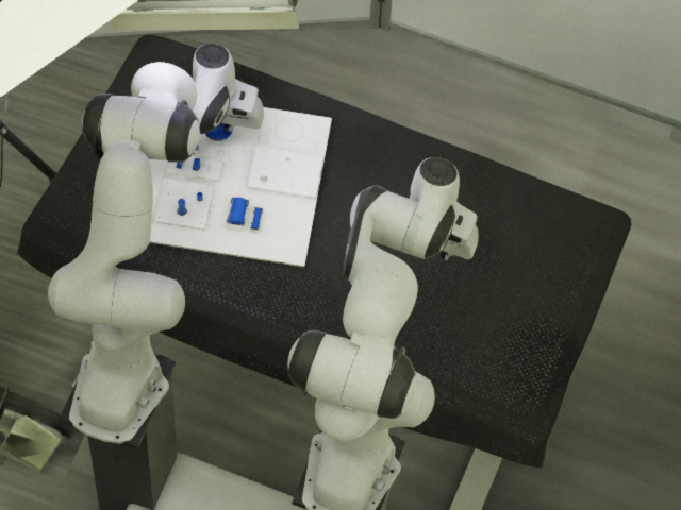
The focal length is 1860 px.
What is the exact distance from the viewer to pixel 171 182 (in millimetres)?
4013

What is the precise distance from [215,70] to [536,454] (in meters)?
1.021

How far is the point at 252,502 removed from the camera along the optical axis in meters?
4.233

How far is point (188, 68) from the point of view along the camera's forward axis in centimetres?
418.0

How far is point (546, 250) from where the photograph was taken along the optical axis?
13.114 feet

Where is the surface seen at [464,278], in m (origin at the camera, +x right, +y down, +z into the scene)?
(0.264, 0.051, 3.952)

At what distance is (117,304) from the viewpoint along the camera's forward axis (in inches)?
135.76

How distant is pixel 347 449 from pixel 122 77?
1.084 m

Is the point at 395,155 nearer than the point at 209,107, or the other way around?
the point at 209,107

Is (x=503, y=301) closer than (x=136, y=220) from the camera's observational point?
No

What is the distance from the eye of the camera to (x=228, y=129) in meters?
4.039

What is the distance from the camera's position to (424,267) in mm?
3961

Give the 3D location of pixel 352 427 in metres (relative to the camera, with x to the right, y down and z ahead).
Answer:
(0.021, 0.294, 3.151)

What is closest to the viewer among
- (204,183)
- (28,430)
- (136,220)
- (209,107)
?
(136,220)

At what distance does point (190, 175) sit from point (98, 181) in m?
0.663

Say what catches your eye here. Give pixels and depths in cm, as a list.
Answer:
- large blue cylinder (239, 214): 395.6 cm
- beige block (30, 446): 448.0 cm

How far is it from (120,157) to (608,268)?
3.850 feet

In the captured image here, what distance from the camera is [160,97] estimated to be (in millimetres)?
3449
